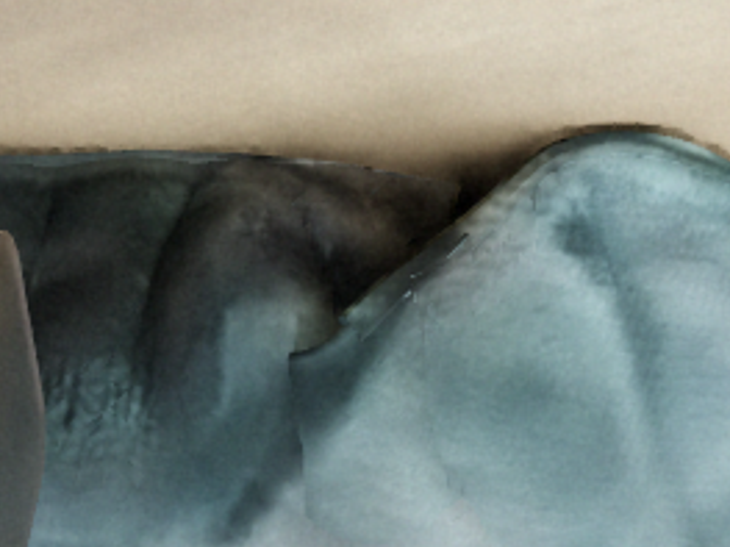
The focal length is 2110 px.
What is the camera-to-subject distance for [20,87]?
0.979 ft

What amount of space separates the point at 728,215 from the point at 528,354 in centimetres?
3.5

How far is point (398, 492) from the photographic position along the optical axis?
29.5cm

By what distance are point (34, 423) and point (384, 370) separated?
0.476ft

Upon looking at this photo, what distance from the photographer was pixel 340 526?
298mm

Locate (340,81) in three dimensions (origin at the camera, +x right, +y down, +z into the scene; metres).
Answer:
(-0.003, -0.027, 0.294)

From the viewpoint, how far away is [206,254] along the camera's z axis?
291mm

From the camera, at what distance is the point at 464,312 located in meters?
0.294

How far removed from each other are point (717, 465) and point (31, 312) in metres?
0.104

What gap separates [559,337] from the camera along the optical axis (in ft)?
0.982

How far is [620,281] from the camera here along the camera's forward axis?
0.300 m

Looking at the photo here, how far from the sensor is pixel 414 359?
29.1 centimetres

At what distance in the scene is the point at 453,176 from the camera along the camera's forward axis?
0.306 meters

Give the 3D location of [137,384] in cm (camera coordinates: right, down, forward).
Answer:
(-3.1, 1.5, 29.2)

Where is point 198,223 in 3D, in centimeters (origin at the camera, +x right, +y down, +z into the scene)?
(-2.3, -0.7, 29.7)
